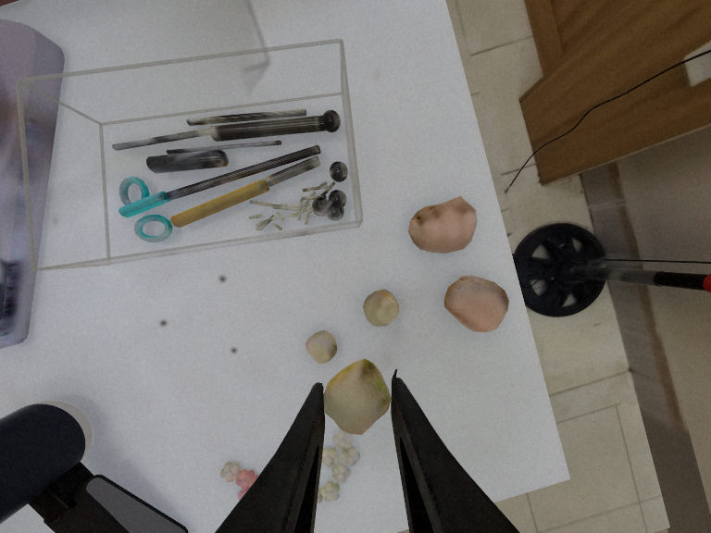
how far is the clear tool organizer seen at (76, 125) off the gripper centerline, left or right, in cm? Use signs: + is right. -16.7
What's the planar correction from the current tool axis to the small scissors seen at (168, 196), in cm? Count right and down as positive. [-11.7, -7.1]
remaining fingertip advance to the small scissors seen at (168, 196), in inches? 3.1
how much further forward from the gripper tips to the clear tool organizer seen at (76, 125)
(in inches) 3.5
